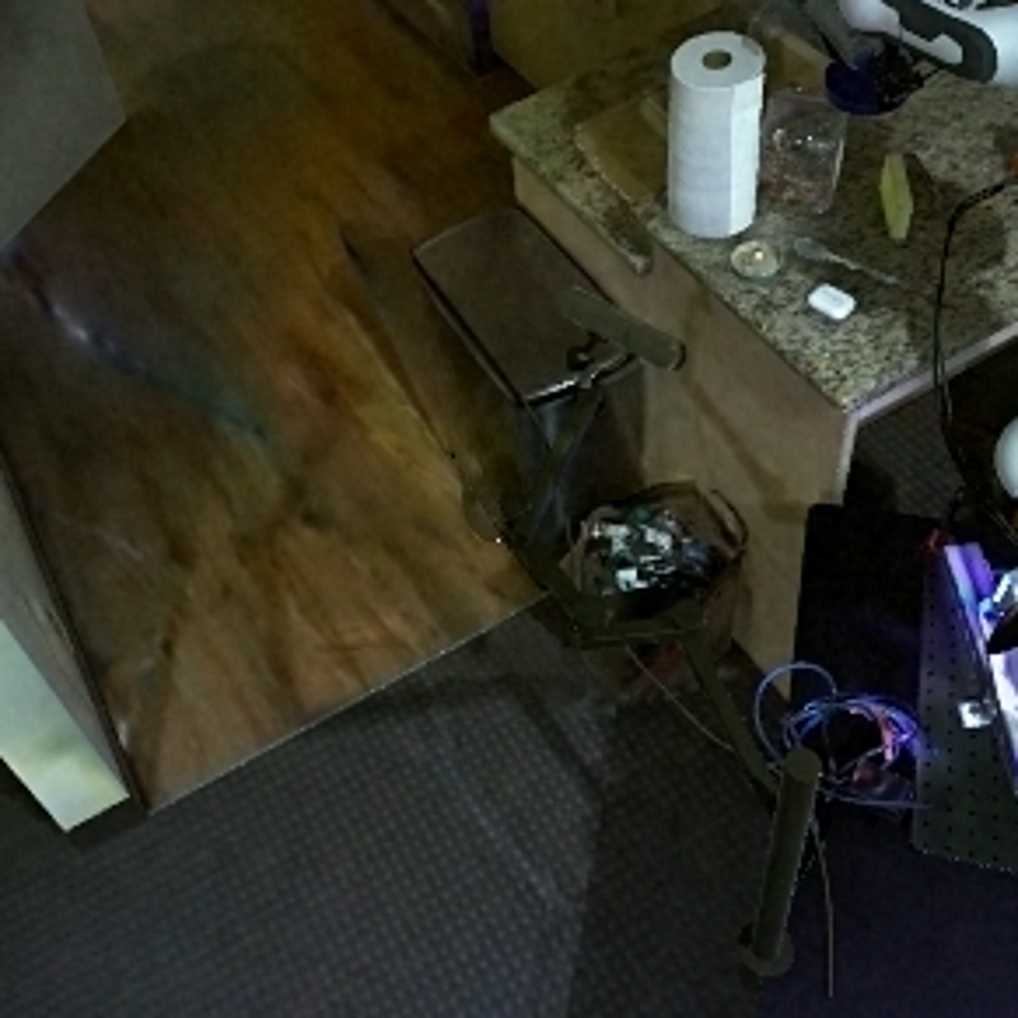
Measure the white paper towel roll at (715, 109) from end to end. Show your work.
Actual span ≈ 30.7 cm
Edge pixels: (707, 237), (720, 31)
Apparent span = √((720 - 707)² + (237 - 31)²) = 206 px
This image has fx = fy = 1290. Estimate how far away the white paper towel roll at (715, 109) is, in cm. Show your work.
Depth = focal length · actual span / apparent span = 1290 · 30.7 / 206 = 192.2 cm
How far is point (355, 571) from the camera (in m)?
2.840
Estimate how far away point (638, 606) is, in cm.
230.2
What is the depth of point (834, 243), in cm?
192.7
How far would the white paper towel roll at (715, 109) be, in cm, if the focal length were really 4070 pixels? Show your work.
Depth = focal length · actual span / apparent span = 4070 · 30.7 / 206 = 606.5 cm
